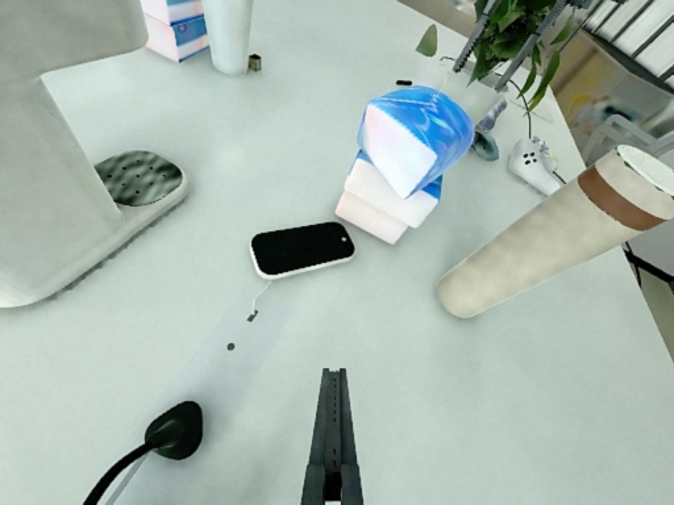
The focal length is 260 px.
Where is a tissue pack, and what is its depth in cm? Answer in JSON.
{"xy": [414, 133], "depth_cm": 23.2}
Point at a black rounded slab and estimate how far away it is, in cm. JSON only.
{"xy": [319, 247], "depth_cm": 31.6}
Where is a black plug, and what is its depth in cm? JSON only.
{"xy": [167, 432], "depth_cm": 16.4}
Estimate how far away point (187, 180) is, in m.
0.311
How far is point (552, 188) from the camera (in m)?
0.583
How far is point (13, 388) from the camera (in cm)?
18.6
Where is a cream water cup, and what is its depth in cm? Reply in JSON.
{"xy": [564, 224], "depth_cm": 20.7}
